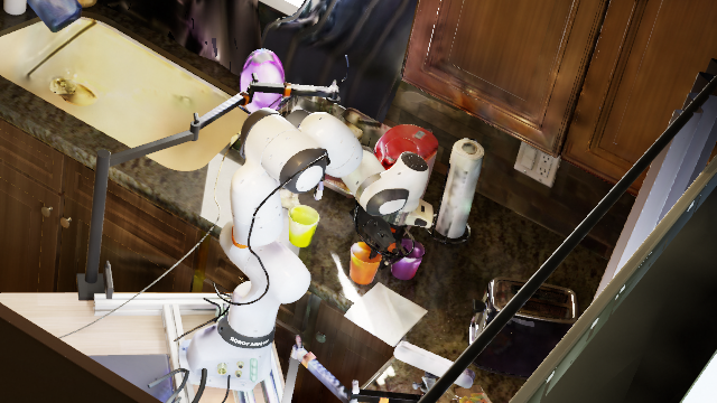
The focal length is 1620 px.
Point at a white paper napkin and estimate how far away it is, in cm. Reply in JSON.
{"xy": [371, 312], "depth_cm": 398.4}
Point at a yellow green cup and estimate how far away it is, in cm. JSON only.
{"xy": [299, 228], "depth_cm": 408.2}
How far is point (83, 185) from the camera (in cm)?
436.6
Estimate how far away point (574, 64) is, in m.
3.606
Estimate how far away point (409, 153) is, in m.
3.784
